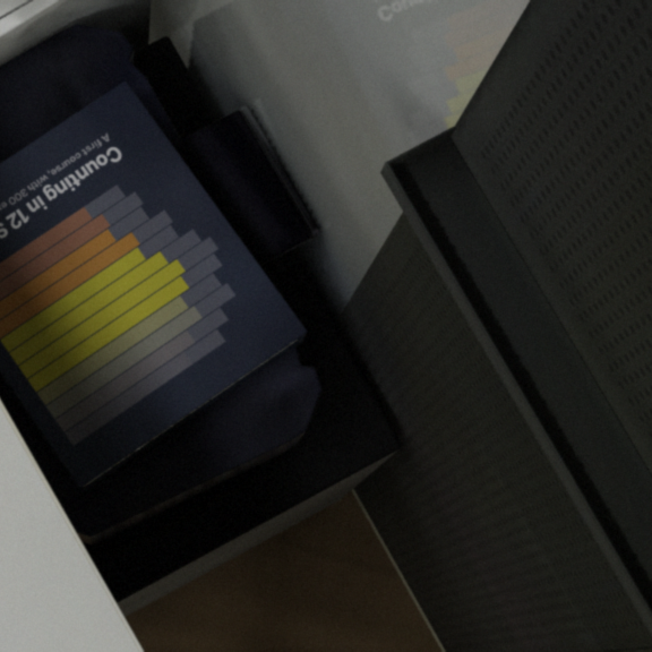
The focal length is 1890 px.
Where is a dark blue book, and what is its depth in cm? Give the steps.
Position in the image: (91, 286)
Endpoints: (15, 153), (195, 414)
Span in pixels = √((195 - 15)² + (414 - 153)²) = 317 px
Actual span ≈ 23.8 cm
Distance = focal length × actual span / span in pixels = 1890 × 23.8 / 317 = 141.9 cm
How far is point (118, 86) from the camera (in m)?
1.425
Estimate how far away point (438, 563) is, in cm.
165.5
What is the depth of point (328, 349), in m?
1.512
